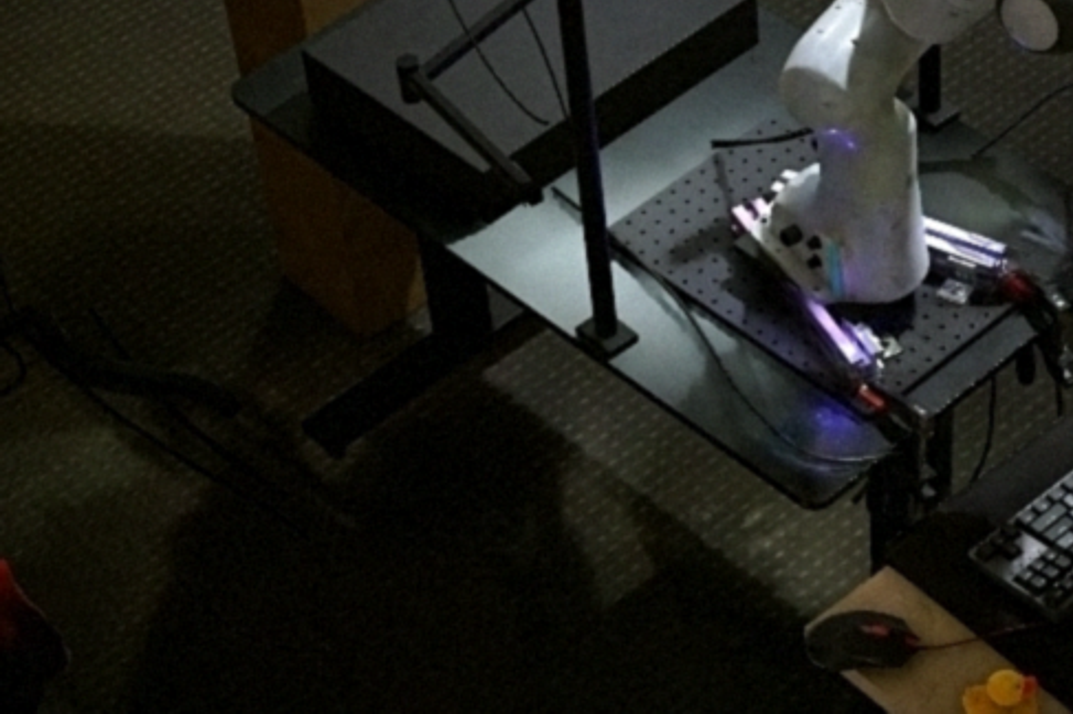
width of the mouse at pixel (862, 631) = 0.06 m
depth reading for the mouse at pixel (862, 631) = 3.08 m
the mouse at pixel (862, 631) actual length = 0.12 m
